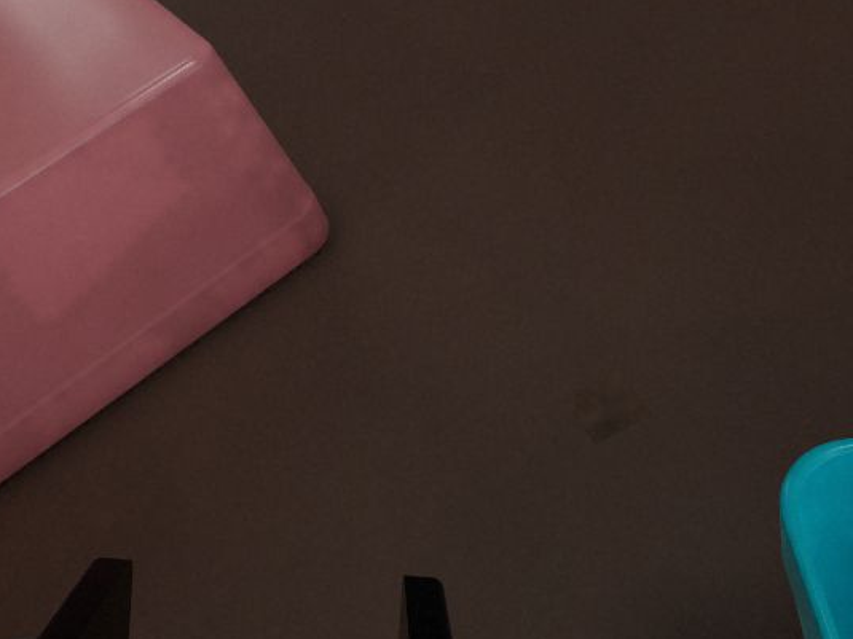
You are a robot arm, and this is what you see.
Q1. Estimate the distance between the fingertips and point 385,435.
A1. 0.187 m

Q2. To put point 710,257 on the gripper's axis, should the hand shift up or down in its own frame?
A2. up

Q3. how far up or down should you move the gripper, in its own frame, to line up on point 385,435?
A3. down 0.020 m

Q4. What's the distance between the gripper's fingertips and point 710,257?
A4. 0.252 m

